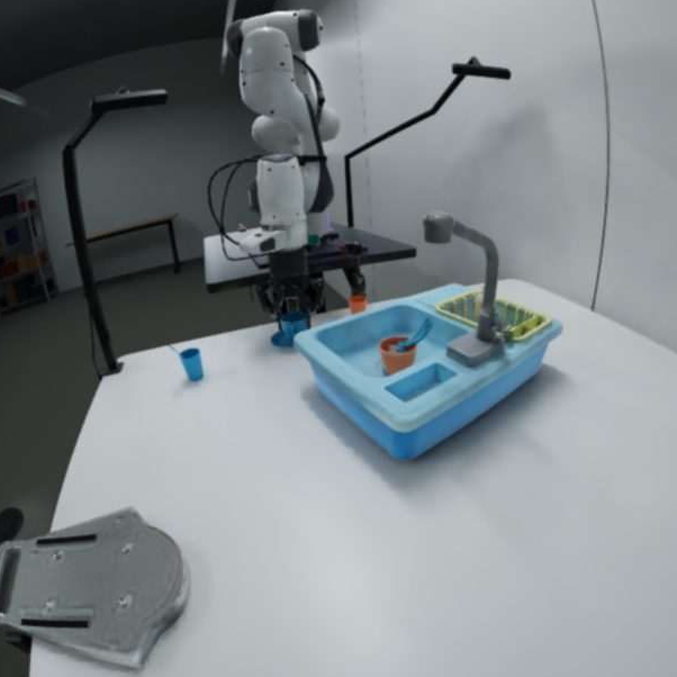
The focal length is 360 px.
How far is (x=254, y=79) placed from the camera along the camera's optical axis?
0.539m

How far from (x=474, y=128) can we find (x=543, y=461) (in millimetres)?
1133

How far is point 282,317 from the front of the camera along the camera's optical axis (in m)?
0.749

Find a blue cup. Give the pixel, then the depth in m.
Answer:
[193,372], 0.620 m

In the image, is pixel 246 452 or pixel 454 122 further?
pixel 454 122

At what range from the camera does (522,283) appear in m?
1.014

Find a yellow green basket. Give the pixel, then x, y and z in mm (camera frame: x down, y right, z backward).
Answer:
(540, 318), at (-34, 348, -547)

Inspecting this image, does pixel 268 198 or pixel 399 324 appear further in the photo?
pixel 399 324

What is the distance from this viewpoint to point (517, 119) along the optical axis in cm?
85.2

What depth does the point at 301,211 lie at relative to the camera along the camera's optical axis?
634mm

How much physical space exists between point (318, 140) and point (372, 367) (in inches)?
18.50

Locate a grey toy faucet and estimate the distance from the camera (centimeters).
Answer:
[484, 346], 44.4 centimeters

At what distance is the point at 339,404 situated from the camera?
0.519m

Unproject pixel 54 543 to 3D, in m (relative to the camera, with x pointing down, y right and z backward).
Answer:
(0.240, -0.335, -0.275)

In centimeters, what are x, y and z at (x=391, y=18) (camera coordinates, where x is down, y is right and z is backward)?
(-153.6, 24.7, -121.2)

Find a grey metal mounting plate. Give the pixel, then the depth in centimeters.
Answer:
(132, 592), 24.4 centimeters

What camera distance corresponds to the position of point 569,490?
0.341m

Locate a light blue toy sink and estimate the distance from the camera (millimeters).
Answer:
(404, 395), 438 millimeters

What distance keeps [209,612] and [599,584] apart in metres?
0.382

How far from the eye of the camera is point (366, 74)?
5.296ft

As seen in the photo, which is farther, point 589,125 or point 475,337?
point 589,125

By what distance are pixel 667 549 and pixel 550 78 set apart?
1.083 m
